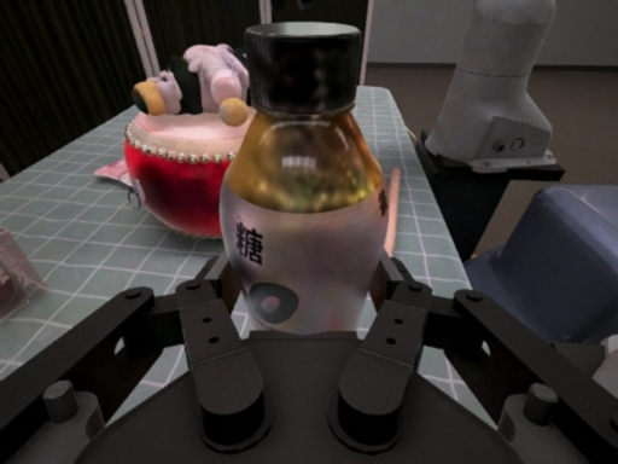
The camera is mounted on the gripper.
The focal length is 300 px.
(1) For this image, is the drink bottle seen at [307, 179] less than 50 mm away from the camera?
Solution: no
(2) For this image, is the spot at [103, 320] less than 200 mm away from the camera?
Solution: yes
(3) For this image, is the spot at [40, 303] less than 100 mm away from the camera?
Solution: no
